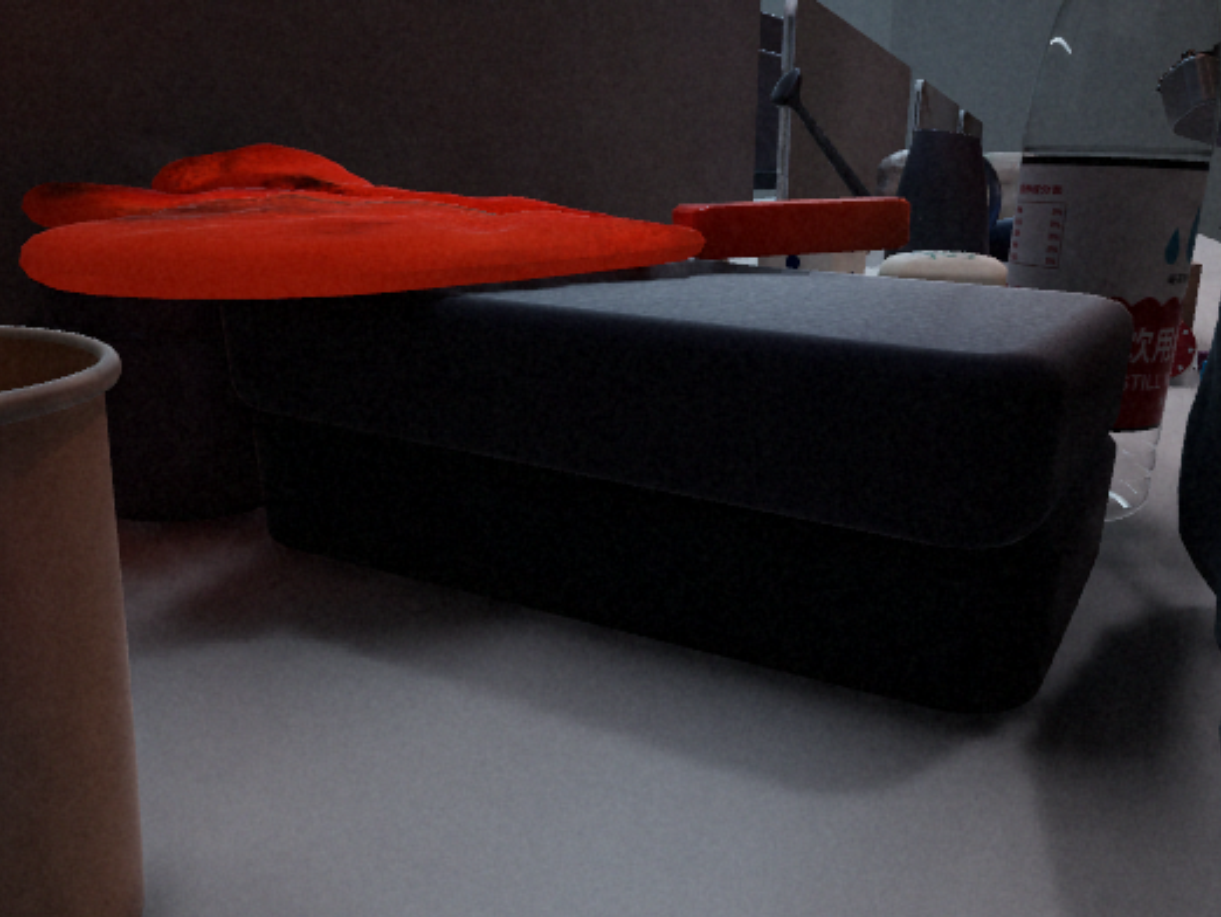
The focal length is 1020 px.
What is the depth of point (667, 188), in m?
0.96
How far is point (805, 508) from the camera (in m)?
0.23
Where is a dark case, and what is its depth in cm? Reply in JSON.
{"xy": [829, 398], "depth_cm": 22.3}
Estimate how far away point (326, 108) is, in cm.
49.7
